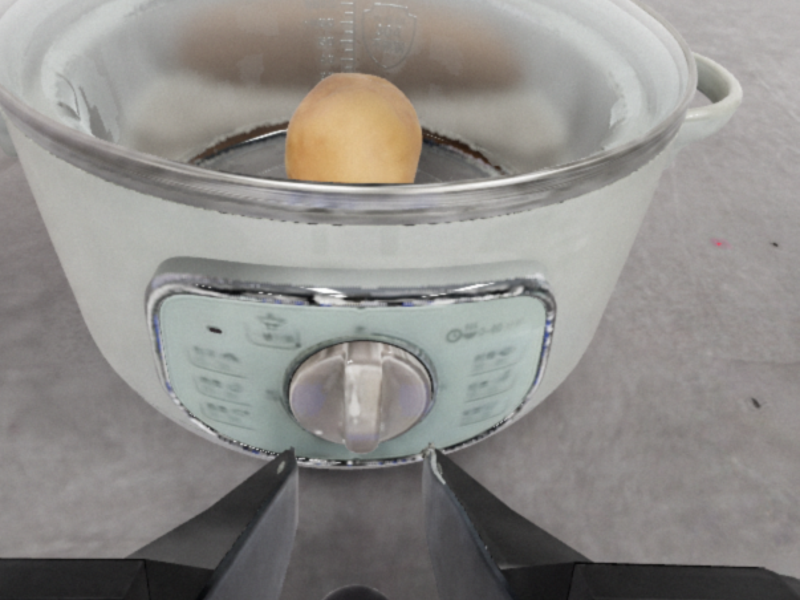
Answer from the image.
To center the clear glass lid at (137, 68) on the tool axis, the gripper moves 2.1 inches to the left and 3.6 inches up.
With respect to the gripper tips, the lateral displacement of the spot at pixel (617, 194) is 2.7 inches to the right.
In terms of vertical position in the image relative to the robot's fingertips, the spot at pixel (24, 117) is further up.
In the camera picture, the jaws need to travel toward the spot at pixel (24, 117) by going up.
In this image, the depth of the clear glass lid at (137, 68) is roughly 5.1 inches.
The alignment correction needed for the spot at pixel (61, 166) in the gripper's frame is 2.9 inches to the left and 2.8 inches up.
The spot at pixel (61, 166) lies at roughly 5.3 inches from the camera.
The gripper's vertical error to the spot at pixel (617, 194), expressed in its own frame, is 2.5 inches up.
